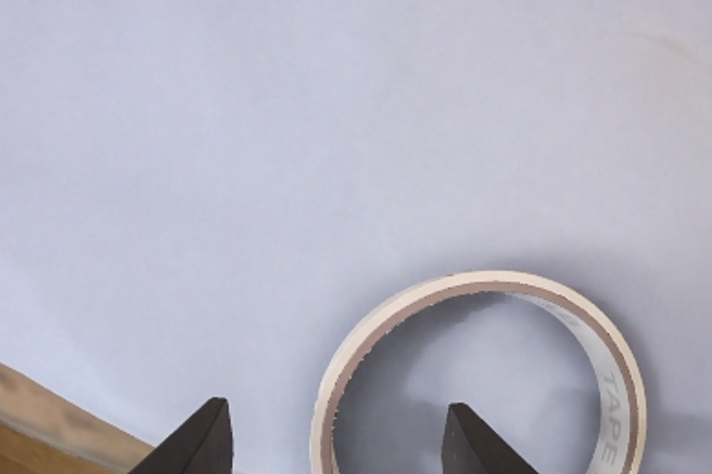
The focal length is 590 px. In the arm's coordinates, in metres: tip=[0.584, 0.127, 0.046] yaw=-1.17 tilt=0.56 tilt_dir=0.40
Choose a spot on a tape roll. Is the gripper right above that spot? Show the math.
Tape roll: at (621, 473)
Spot straight below the gripper: (338, 404)
Error right in the picture ≈ 0.068 m
Error up in the picture ≈ -0.021 m
Picture right, in the arm's axes = (cos(yaw), sin(yaw)) = (cos(-1.17), sin(-1.17)) = (0.390, -0.921)
Picture up, in the arm's axes = (-sin(yaw), cos(yaw)) = (0.921, 0.390)
Move = error right × picture right + error up × picture up = 0.068 × (0.390, -0.921) + (-0.021) × (0.921, 0.390) = (0.007, -0.071) m
Goal = tip + move = (0.584, 0.127) + (0.007, -0.071) = (0.591, 0.056) m
Distance to move = √(0.007² + (-0.071)²) = 0.071 m
Lined up (within 0.02 m)? 0.071 ≥ 0.02, so no
